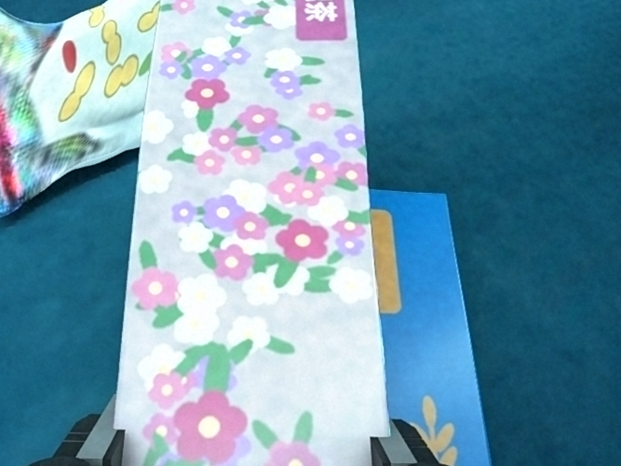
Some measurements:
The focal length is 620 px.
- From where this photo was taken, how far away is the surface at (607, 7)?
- Roughly 0.418 m
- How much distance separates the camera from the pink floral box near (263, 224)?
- Roughly 0.150 m
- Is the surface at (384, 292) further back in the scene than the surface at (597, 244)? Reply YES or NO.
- NO
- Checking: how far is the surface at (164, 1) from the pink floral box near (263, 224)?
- Roughly 0.083 m
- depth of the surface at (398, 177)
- Roughly 0.335 m
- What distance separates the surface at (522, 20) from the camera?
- Roughly 0.405 m
